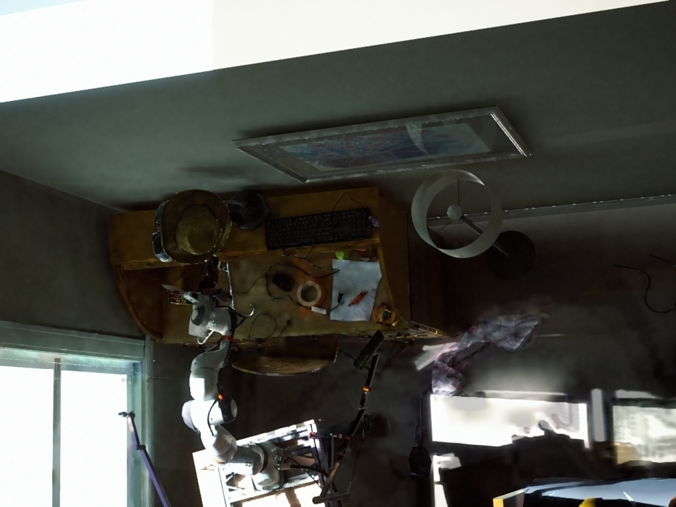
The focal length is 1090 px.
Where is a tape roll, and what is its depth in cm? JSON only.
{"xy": [299, 294], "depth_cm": 491.8}
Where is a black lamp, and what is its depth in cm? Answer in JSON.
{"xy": [241, 204], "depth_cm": 451.0}
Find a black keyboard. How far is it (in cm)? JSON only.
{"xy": [359, 229], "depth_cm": 444.5}
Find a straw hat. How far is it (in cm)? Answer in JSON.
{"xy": [197, 229], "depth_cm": 424.4}
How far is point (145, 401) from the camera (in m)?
5.057
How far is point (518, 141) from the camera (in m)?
3.923
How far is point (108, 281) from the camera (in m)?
4.882
